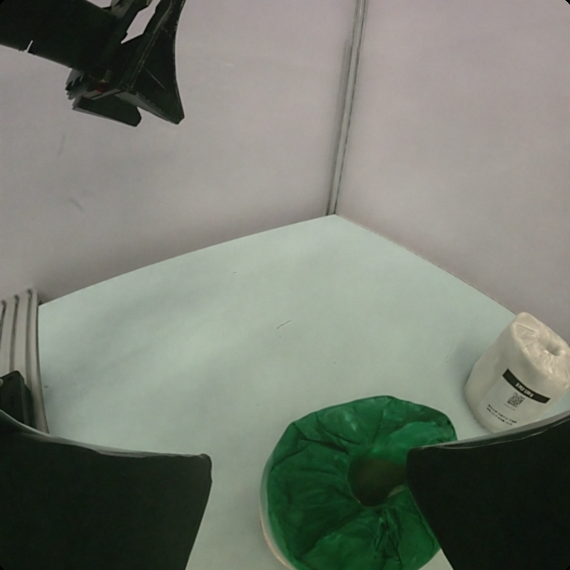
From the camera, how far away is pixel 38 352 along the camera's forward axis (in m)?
0.262

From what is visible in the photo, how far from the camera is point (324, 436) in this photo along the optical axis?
0.404ft

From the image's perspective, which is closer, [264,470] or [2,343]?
[264,470]

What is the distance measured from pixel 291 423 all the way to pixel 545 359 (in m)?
0.252

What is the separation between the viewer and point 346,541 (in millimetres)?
72

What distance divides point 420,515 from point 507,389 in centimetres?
21.0

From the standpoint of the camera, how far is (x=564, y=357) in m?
0.173

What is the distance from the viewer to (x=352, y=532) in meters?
0.075

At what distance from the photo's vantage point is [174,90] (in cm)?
18.8

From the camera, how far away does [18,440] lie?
16 millimetres

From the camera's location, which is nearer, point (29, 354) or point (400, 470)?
point (400, 470)

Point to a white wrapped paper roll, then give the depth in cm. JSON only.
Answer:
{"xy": [513, 386], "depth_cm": 19.8}

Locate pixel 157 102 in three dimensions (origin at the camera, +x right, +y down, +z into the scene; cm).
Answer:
(-10.8, -15.5, 18.1)

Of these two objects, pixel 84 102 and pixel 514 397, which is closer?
pixel 84 102

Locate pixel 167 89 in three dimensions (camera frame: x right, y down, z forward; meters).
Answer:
(-0.102, -0.169, 0.182)

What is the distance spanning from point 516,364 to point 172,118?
0.400 meters

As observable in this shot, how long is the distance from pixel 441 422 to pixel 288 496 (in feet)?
0.285

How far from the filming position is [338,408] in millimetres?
141
